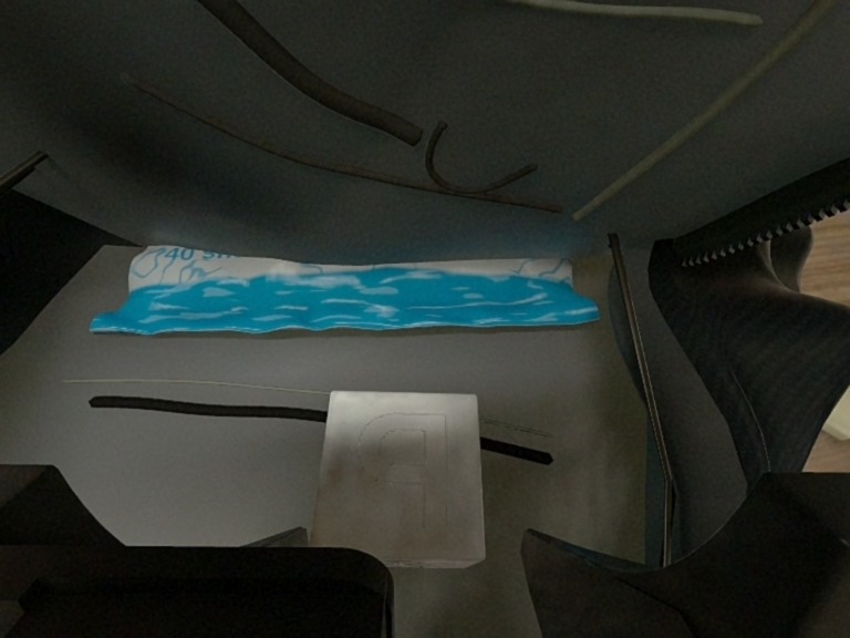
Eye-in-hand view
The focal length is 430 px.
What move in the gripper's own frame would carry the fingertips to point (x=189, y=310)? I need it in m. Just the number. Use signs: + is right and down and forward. -0.104, -0.053, 0.077
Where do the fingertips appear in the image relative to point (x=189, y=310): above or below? below
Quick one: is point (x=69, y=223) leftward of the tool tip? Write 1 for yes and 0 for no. 1
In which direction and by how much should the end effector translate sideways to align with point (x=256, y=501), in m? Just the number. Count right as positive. -0.064
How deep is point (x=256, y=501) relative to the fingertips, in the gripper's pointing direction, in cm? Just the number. 2.4
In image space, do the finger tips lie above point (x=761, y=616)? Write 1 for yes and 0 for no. 1
